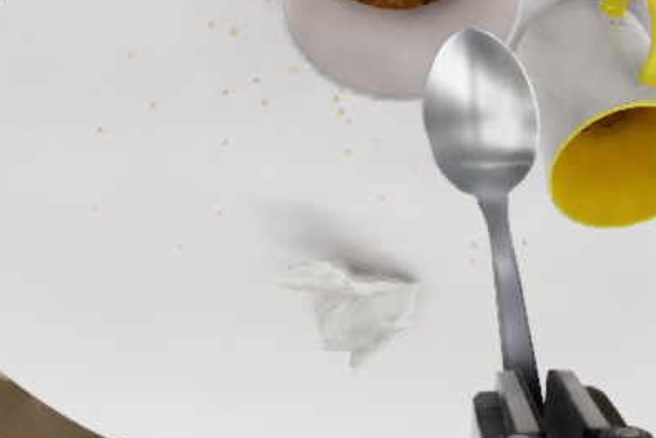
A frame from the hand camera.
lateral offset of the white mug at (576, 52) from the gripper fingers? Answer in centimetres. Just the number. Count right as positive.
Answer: 4.9
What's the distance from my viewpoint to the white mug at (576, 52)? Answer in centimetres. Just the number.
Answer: 28.2
